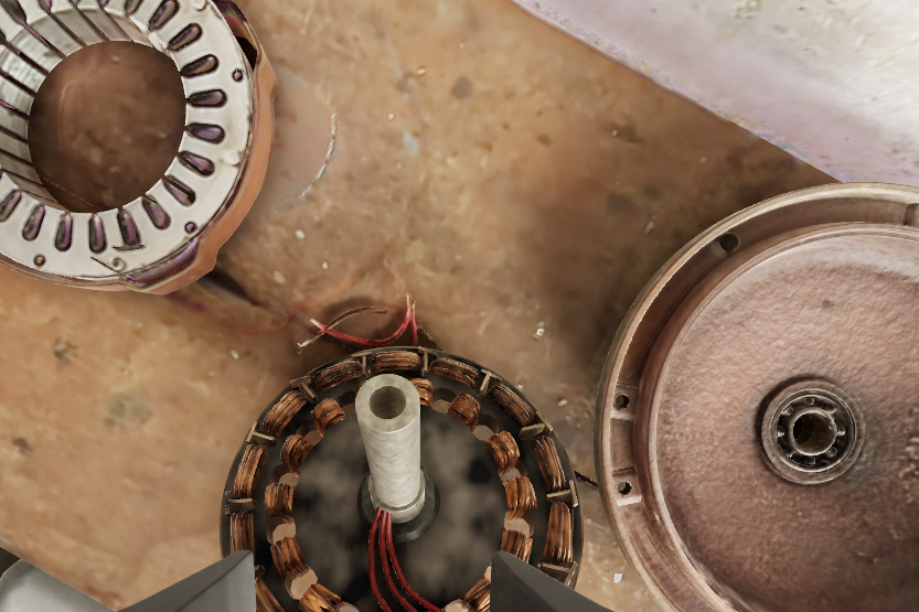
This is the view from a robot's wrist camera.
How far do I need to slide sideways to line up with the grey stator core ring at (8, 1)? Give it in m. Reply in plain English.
Roughly 0.156 metres to the left for the grey stator core ring.
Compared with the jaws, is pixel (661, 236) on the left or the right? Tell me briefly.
I'd say right.
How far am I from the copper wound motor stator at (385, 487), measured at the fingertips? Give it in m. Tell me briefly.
Distance is 0.068 metres.
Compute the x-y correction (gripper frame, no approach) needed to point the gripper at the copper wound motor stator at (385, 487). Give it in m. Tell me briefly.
You'd move 0.003 metres to the right and 0.015 metres down.
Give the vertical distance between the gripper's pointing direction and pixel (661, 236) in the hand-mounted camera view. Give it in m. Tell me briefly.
About 0.061 metres up.
